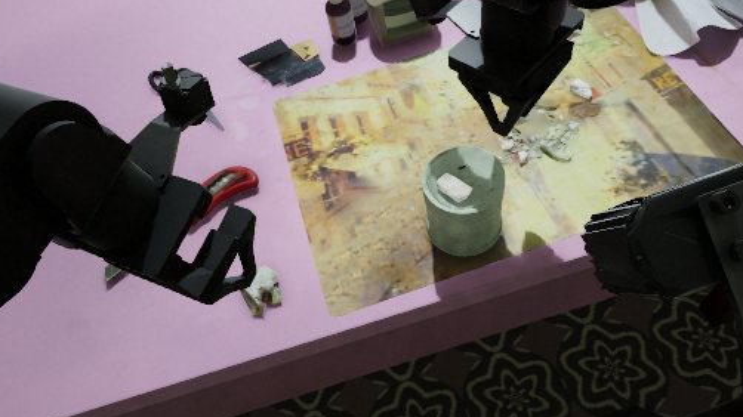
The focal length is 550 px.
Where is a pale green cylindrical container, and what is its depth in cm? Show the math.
Pixel: (461, 225)
Edge pixels: (464, 146), (464, 255)
Apparent size = 255 − 146 = 109 px
Physical size ≈ 10.9 cm
Depth = focal length × physical size / apparent size = 550 × 10.9 / 109 = 55.0 cm
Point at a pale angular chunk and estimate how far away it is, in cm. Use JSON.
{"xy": [252, 296], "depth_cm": 55.5}
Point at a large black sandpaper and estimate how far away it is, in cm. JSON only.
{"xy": [264, 65], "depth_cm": 77.4}
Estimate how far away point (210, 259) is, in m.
0.35
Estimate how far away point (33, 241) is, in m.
0.27
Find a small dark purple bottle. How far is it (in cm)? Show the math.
Pixel: (344, 14)
Edge pixels: (337, 3), (345, 45)
Apparent size = √((345 − 337)² + (45 − 3)²) = 43 px
Physical size ≈ 6.0 cm
Depth = focal length × physical size / apparent size = 550 × 6.0 / 43 = 76.7 cm
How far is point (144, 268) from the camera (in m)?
0.33
